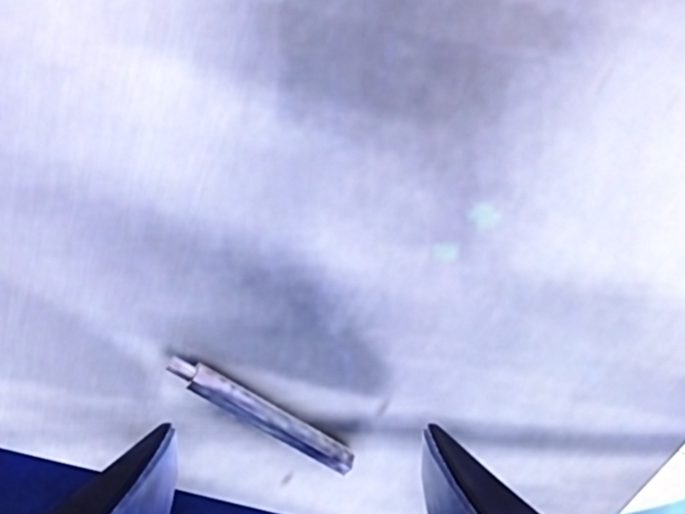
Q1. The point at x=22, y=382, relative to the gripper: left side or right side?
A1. Left for the point at x=22, y=382.

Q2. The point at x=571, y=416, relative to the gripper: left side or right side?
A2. Right for the point at x=571, y=416.

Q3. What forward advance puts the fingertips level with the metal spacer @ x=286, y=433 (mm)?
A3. Roughly 7 mm.

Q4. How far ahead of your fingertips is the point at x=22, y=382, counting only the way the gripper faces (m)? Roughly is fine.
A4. Roughly 0.01 m ahead of the tips.

